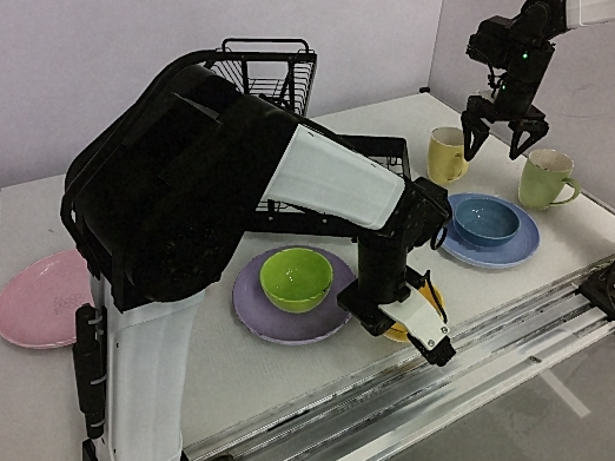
Operator: Which is nearer to the camera, would you say: the dark blue bowl at <469, 218> or the lime green bowl at <305, 285>?
Robot: the lime green bowl
Operator: What distance is the green mug at <548, 185> from the camera at? Say it as you would aloud.
Robot: eighty-three centimetres
Operator: Depth check: which is nearer the camera, the spot at pixel <549, 164> or the spot at pixel <494, 118>?
Robot: the spot at pixel <494, 118>
Operator: Judging from the image, how far is the spot at pixel <549, 164> from the green mug at <548, 185>? Say it as you would aloud.
Robot: eight centimetres
Operator: How far is the spot at pixel <165, 375> from me, looking through this camera? Say it as you would aloud.
Robot: thirty-one centimetres
Operator: Tell me how far into the scene the spot at pixel <606, 334> sits, measured from the camera. Say it as you would aloud.
Robot: sixty-five centimetres
Operator: Tell me if the spot at pixel <98, 434> is farther away than the spot at pixel <597, 327>. (Y/N)
Robot: N
Operator: The spot at pixel <239, 341> — depth? Say it as you would aloud.
Robot: sixty-six centimetres
